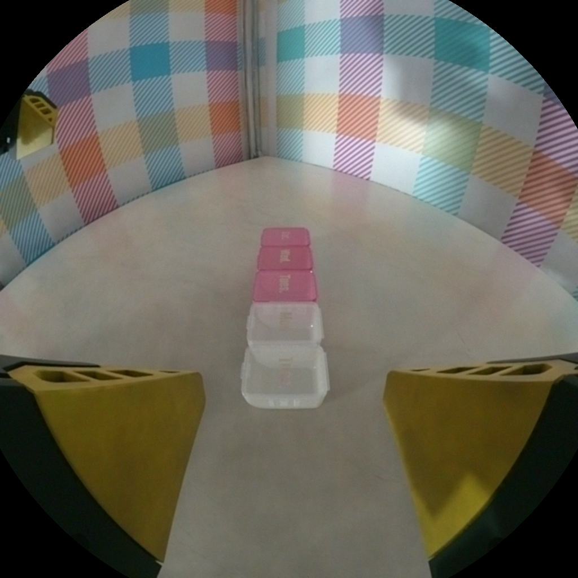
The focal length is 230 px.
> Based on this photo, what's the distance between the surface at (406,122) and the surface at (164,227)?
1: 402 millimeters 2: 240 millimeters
1
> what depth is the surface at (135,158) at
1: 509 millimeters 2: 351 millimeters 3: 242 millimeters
2
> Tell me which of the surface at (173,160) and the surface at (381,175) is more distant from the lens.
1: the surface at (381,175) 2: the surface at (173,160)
2
